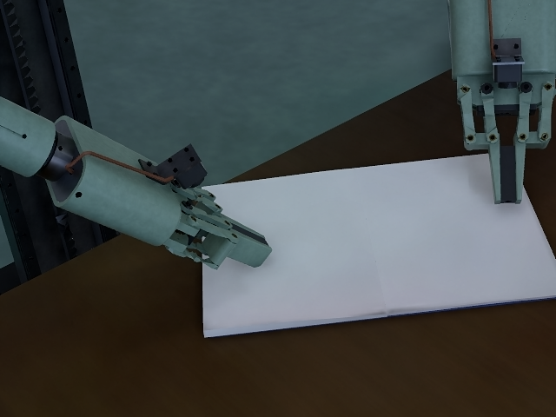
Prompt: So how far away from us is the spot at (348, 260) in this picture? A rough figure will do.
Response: 95 cm

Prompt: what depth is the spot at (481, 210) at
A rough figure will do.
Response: 99 cm

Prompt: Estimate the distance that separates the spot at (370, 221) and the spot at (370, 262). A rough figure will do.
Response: 6 cm

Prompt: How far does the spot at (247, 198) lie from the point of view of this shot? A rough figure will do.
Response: 104 cm

